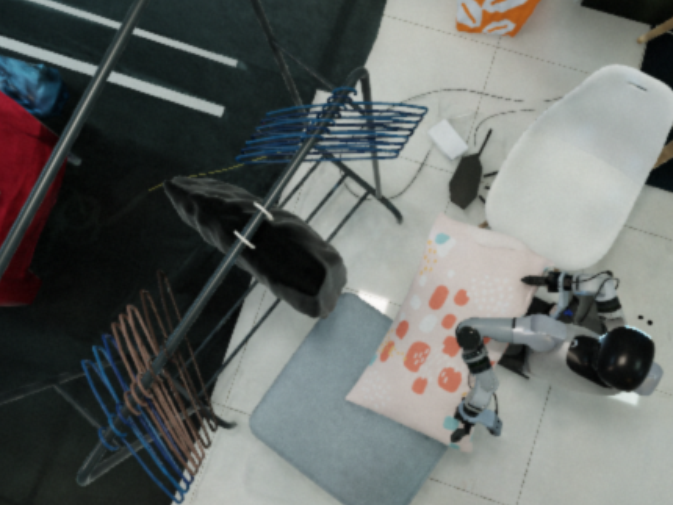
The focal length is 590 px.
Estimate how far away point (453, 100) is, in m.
2.55
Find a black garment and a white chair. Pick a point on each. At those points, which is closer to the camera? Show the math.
Black garment: at (276, 257), depth ≈ 135.2 cm
White chair: at (587, 149), depth ≈ 202.7 cm
Compare the depths: 135.2 < 202.7
Answer: black garment
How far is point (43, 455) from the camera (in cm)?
236.4
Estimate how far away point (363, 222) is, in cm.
248.0
